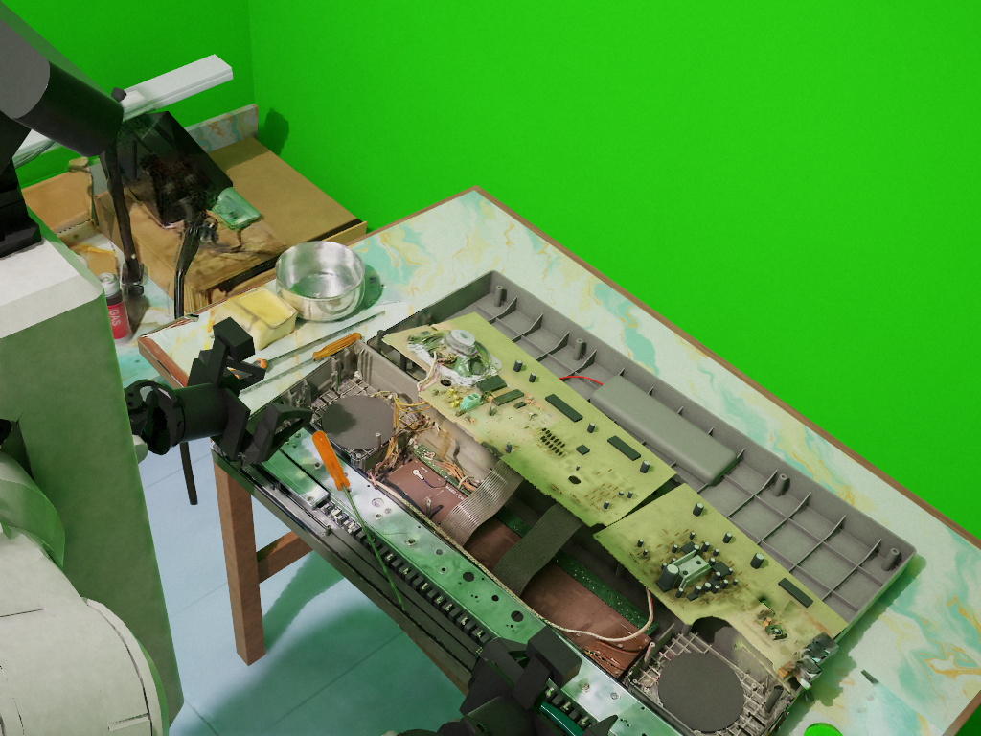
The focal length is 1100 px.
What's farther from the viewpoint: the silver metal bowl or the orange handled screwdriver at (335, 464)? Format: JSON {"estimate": "silver metal bowl"}
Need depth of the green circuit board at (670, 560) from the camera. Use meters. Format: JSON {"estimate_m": 1.22}
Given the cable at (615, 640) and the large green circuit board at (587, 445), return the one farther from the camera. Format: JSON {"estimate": "large green circuit board"}
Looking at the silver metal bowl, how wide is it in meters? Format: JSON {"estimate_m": 0.12}
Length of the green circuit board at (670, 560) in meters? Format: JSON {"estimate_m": 0.26}
